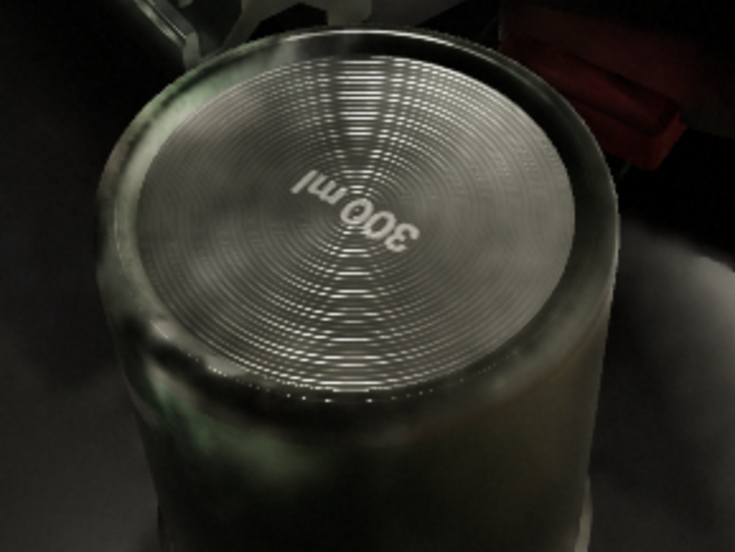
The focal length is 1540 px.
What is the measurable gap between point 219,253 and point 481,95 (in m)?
0.04

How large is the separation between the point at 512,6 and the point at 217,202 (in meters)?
0.10

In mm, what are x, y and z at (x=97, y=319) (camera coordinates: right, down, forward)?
(-44, 7, 253)

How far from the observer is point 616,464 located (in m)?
0.23

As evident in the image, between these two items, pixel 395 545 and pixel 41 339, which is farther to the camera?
pixel 41 339

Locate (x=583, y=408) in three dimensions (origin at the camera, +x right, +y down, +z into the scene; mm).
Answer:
(25, 15, 181)

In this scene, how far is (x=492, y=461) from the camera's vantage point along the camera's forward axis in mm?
169

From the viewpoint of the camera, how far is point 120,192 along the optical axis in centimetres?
17.6

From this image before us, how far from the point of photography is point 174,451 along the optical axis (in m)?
0.18

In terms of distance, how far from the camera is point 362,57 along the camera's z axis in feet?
0.62

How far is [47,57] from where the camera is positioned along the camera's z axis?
29.0cm

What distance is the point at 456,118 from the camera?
7.23 inches

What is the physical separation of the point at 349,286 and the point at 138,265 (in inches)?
0.92

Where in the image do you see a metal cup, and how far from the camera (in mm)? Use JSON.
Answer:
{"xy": [319, 268], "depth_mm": 171}

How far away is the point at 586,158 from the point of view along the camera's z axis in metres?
0.18

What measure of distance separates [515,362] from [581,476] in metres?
0.04
